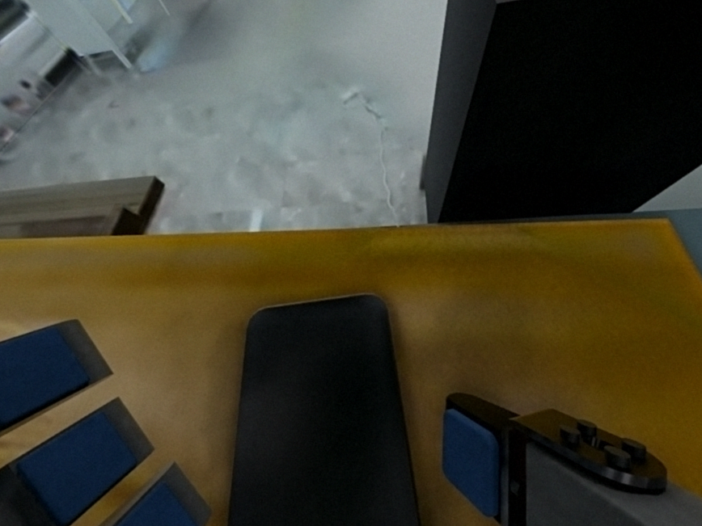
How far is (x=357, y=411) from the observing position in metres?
0.10

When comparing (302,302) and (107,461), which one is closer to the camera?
(107,461)

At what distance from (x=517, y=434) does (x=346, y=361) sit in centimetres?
6.7

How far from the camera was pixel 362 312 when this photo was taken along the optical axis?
119 mm

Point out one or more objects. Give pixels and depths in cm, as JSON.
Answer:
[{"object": "black phone", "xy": [334, 501], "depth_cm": 8.8}]

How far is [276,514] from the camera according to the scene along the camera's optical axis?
3.52 inches

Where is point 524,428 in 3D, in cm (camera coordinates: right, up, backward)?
(4.5, -4.5, -5.9)

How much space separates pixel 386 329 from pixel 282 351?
0.172 feet

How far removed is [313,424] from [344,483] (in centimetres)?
2.3

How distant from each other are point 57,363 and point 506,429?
0.14 m

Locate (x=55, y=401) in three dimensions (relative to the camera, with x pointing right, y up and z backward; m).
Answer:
(-0.092, -0.046, -0.075)

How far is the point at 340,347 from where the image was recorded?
11.3 centimetres

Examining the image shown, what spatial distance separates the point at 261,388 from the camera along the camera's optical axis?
11.1 centimetres

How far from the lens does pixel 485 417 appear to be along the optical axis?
7.2 centimetres

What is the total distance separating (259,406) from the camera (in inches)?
4.24

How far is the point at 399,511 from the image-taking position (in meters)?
0.08

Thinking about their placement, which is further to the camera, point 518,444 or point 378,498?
point 378,498
